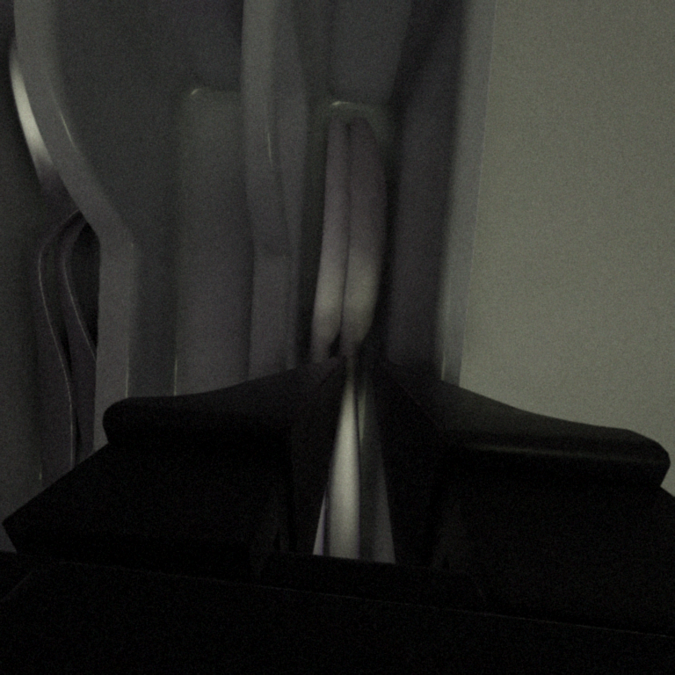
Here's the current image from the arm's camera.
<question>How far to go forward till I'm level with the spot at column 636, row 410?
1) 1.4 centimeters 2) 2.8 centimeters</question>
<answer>2)</answer>
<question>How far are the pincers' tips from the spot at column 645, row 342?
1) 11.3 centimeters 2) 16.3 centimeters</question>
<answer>2)</answer>
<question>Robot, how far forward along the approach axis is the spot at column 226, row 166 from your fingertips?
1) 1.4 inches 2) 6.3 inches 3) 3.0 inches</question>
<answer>1)</answer>
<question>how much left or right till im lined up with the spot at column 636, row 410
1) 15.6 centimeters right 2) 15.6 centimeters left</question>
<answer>1)</answer>
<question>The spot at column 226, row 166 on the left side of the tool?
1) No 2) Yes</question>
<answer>2)</answer>
